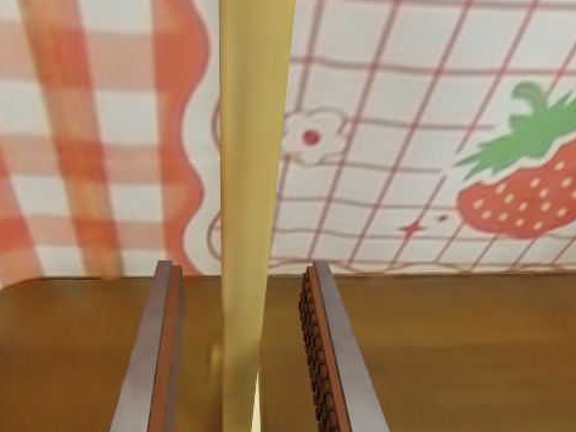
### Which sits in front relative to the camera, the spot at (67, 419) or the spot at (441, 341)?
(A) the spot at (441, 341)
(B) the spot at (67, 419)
(B)

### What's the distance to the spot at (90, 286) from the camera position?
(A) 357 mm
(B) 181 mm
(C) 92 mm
(A)

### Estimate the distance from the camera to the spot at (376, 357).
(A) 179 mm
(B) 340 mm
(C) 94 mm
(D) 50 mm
(B)

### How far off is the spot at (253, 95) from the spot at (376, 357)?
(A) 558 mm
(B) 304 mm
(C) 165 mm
(B)

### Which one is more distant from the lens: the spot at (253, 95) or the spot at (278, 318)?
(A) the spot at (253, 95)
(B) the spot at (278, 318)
(B)

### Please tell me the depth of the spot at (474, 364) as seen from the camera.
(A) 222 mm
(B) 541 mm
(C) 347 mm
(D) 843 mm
(C)

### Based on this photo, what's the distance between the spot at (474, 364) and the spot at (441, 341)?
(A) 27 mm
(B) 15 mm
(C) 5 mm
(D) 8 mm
(A)

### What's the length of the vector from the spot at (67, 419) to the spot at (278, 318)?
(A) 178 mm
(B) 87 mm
(A)

